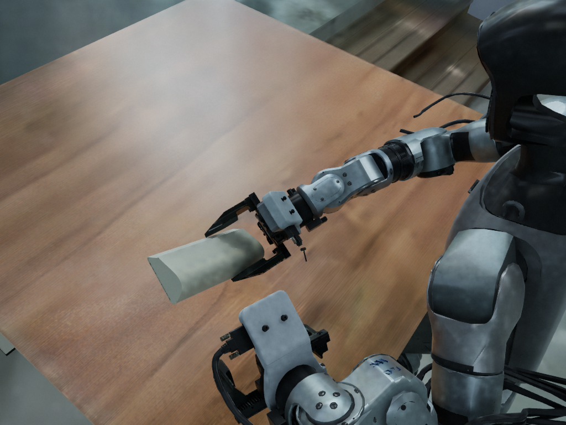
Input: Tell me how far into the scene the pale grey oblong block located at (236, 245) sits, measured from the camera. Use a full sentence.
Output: In this image, the depth of the pale grey oblong block located at (236, 245) is roughly 68.0 cm.
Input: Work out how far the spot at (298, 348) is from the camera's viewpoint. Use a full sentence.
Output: The estimated depth of the spot at (298, 348) from the camera is 44.6 cm.
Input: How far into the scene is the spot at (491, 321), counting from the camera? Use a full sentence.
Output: The distance between the lens and the spot at (491, 321) is 44.0 cm.
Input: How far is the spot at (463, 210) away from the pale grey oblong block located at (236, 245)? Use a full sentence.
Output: Measured point to point, the spot at (463, 210) and the pale grey oblong block located at (236, 245) are 30.1 cm apart.
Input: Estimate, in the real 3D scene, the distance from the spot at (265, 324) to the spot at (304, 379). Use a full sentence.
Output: The estimated distance from the spot at (304, 379) to the spot at (265, 324) is 5.8 cm.
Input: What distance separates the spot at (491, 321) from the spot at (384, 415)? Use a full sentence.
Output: The vector from the spot at (491, 321) to the spot at (384, 415) has a length of 13.3 cm.
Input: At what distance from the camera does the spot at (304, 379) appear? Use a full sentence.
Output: The spot at (304, 379) has a depth from the camera of 42.3 cm.
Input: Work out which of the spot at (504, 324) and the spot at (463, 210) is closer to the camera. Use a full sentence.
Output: Weighing the spot at (504, 324) against the spot at (463, 210) for camera distance, the nearer is the spot at (504, 324).
